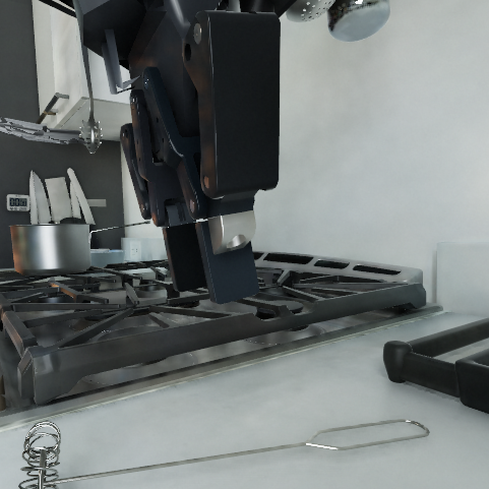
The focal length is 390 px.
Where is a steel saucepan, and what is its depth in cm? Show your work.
Pixel: (67, 247)
Opposite edges: (79, 223), (81, 272)
Size in pixels = sqrt((81 - 79)^2 + (272 - 223)^2) = 49 px
Real size: about 10.5 cm
Distance from the camera = focal length * real size / size in pixels = 390 * 10.5 / 49 = 83.6 cm
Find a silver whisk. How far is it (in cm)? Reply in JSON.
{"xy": [42, 485], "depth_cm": 16.8}
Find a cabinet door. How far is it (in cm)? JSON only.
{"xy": [65, 84], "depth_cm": 121.0}
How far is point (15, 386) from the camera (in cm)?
41.7
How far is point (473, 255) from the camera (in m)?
0.549
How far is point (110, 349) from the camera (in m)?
0.315
